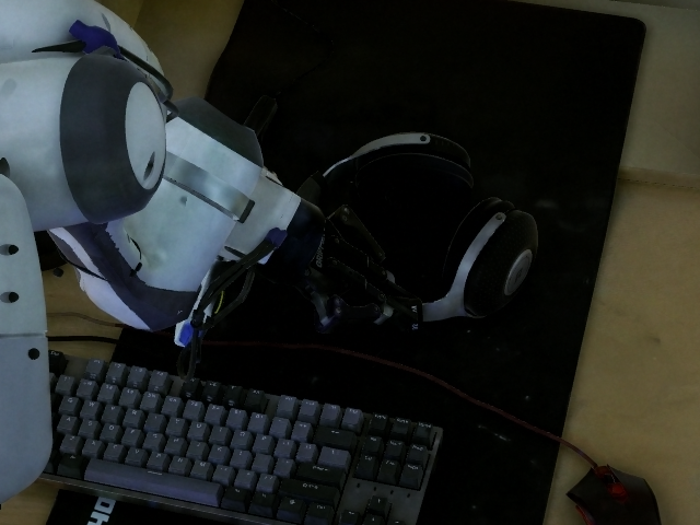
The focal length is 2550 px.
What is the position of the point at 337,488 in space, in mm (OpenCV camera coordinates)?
(-10, 188, 2117)

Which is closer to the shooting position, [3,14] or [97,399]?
[3,14]

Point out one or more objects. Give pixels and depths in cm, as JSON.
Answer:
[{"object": "headphones", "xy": [424, 161], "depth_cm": 230.1}, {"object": "keyboard cable", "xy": [119, 343], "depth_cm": 226.0}]

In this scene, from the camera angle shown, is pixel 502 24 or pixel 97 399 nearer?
pixel 97 399

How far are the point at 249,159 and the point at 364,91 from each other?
485 millimetres

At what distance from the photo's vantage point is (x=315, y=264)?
216.6cm

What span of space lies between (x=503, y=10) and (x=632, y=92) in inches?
6.84

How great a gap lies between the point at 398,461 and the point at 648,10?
672 millimetres

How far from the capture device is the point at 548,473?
2.163 m

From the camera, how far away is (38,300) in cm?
155.9

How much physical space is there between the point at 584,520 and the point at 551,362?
7.16 inches

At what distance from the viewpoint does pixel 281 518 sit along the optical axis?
6.895ft

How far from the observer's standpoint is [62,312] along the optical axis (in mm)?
2281

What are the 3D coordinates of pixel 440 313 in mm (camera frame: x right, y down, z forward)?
(79, 45, 2236)

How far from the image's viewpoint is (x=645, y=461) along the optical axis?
2.178 metres

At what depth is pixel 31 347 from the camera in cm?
154.5

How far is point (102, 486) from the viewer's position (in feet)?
6.976

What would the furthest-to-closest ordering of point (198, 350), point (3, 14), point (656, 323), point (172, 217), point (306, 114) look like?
point (306, 114) → point (656, 323) → point (198, 350) → point (172, 217) → point (3, 14)
